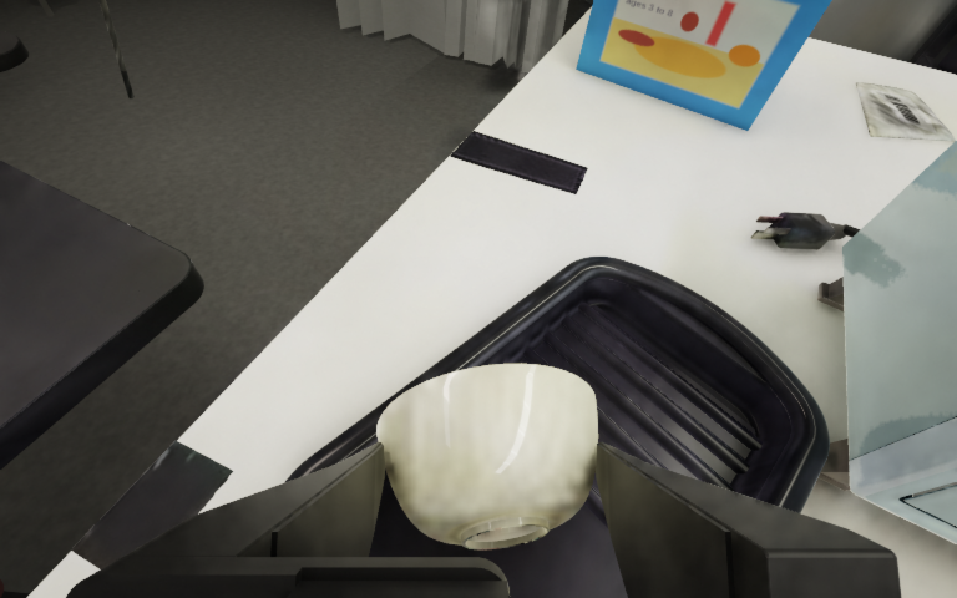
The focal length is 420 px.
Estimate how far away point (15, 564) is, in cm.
78.2
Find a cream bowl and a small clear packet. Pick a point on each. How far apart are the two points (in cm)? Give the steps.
Cream bowl: pixel (452, 465), depth ≈ 11.8 cm
Small clear packet: pixel (887, 104), depth ≈ 49.2 cm
Offset across the image ≈ 55.3 cm
Depth offset = 49.2 - 11.8 = 37.4 cm
Distance = √(offset across the image² + depth offset²) = √(55.3² + 37.4²) = 66.8 cm
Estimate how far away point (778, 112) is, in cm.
46.8
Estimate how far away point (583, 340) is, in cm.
25.1
